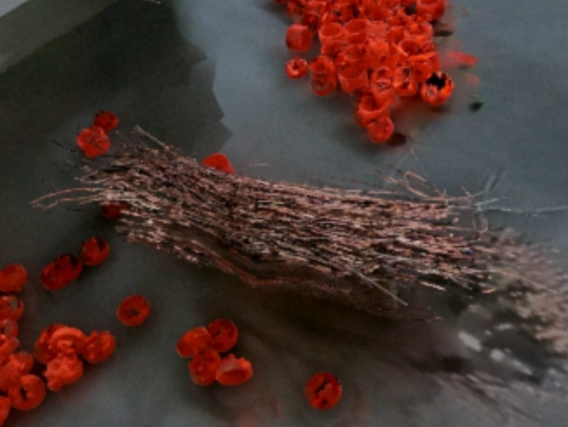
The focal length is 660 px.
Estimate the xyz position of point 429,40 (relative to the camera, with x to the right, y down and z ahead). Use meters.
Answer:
(0.077, -0.091, 0.333)

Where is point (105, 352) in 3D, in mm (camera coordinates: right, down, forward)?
(-71, 56, 281)

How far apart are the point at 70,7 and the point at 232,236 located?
0.289m

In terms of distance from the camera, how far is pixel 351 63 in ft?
1.134

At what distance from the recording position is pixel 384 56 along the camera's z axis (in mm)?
332

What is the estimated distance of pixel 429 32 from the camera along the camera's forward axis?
344 mm

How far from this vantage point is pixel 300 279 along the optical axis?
258 millimetres

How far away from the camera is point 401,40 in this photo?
1.123 feet

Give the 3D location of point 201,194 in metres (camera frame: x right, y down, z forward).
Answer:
(-0.034, -0.009, 0.286)

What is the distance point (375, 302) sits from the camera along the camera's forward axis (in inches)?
9.88

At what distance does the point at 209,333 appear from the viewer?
0.884 feet

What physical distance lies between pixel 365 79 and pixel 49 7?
0.871 feet

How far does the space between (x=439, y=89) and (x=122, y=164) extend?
0.154 metres

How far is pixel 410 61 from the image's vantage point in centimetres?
33.2

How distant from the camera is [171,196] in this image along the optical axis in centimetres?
29.1
